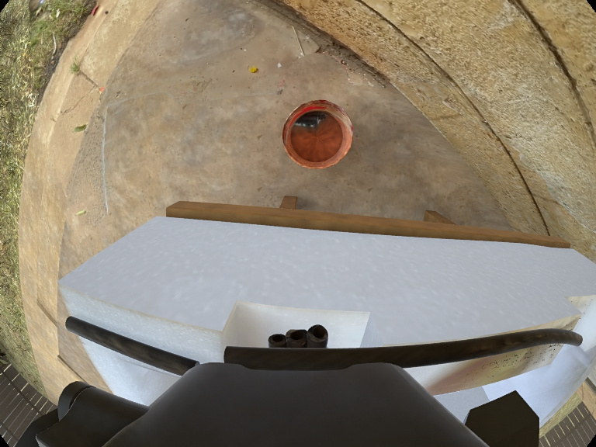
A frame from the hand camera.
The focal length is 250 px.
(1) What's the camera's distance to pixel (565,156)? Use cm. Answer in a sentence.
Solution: I'd estimate 18.7 centimetres.
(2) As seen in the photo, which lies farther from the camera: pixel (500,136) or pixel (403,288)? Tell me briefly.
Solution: Pixel (500,136).
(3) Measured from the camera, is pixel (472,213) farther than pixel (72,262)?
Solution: nope
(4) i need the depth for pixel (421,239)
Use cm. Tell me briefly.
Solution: Maybe 23.9 centimetres.
